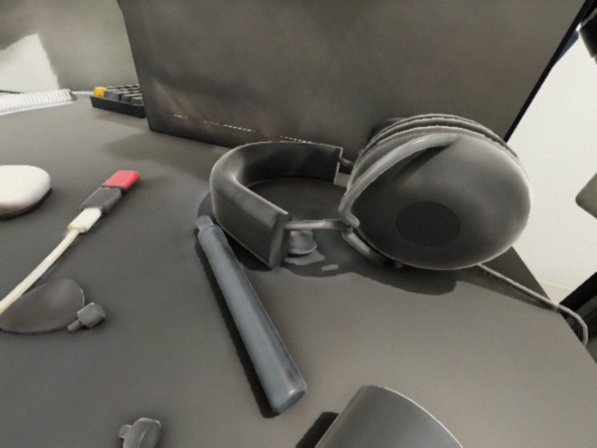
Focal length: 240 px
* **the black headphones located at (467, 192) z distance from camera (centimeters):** 11.8
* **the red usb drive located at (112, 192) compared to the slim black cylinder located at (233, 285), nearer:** slim black cylinder
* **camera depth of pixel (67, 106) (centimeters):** 40.1
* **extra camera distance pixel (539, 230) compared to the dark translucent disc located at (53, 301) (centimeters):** 100.6
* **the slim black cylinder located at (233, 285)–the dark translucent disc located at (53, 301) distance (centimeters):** 8.7
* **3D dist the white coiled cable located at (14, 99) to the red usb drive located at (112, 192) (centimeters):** 34.3
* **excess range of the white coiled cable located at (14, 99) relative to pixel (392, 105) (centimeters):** 10.1
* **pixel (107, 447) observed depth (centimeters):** 8.1
